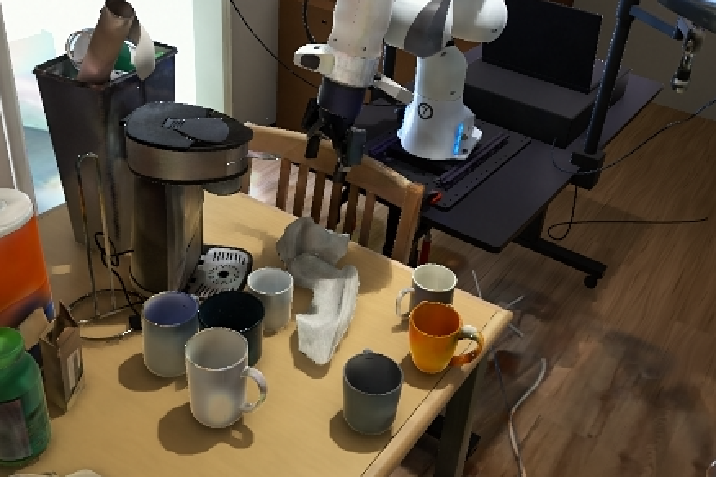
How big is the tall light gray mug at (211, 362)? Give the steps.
Physical size ≈ 14.0 cm
Endpoints: (197, 333), (239, 417)
Size in pixels = √((239 − 197)² + (417 − 333)²) = 94 px
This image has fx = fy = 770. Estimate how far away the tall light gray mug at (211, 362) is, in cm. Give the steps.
Depth = focal length × physical size ÷ size in pixels = 770 × 14.0 ÷ 94 = 114.7 cm
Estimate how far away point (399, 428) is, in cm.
116.5
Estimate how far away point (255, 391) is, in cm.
120.2
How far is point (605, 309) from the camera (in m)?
2.707
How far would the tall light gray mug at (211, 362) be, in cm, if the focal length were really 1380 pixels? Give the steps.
Depth = focal length × physical size ÷ size in pixels = 1380 × 14.0 ÷ 94 = 205.5 cm
